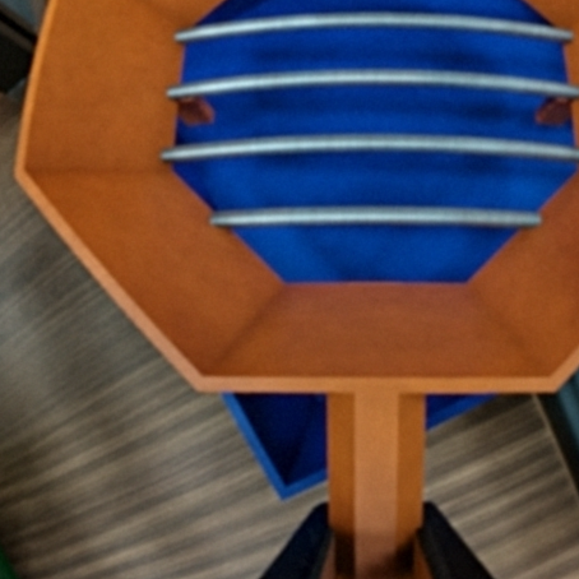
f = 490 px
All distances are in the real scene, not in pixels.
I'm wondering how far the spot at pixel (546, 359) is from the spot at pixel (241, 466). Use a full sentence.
The direct distance between the spot at pixel (241, 466) and the spot at pixel (546, 359) works out to 0.098 m.

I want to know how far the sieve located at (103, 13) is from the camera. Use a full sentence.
The distance from the camera to the sieve located at (103, 13) is 0.098 m.

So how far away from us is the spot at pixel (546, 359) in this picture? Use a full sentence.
The spot at pixel (546, 359) has a depth from the camera of 0.070 m.

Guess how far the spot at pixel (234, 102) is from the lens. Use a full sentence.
The camera sees the spot at pixel (234, 102) at a depth of 0.141 m.

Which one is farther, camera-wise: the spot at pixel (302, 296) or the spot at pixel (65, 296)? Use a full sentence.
Comparing the spot at pixel (65, 296) and the spot at pixel (302, 296), the more distant object is the spot at pixel (65, 296).

